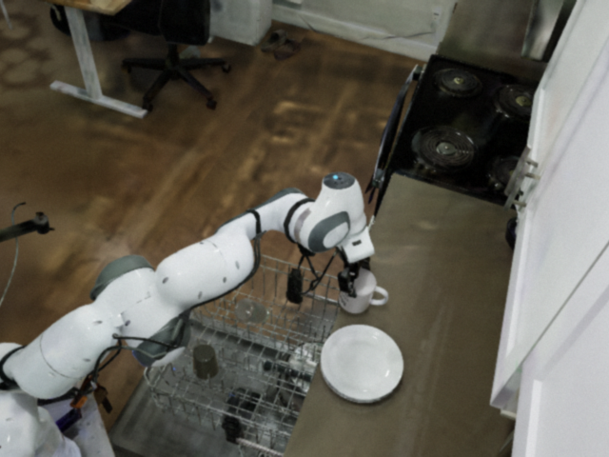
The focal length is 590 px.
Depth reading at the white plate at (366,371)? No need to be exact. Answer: 1.4 m
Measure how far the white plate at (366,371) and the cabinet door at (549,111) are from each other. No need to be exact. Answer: 0.7 m
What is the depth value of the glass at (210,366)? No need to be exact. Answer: 1.7 m
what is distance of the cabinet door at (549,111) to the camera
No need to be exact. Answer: 1.3 m
